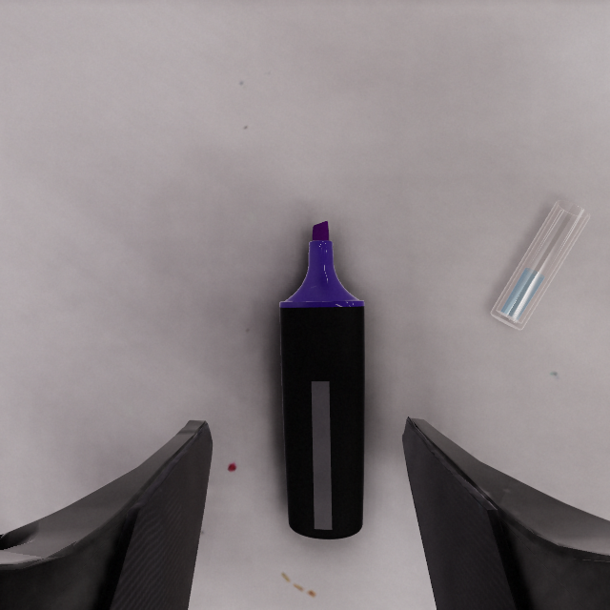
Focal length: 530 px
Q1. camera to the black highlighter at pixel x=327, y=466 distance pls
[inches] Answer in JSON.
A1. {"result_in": 6.6}

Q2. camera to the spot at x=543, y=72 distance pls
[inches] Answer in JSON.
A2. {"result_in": 6.8}

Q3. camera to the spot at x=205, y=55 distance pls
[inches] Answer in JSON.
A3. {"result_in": 7.4}

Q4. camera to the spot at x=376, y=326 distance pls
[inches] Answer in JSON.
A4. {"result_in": 7.1}

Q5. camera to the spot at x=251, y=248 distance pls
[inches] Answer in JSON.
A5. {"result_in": 7.3}

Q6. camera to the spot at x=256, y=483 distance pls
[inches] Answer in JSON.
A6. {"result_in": 7.3}

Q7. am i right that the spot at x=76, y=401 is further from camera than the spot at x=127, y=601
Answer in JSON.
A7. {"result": true}

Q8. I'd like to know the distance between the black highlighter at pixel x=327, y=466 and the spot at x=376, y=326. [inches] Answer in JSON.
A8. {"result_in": 1.9}

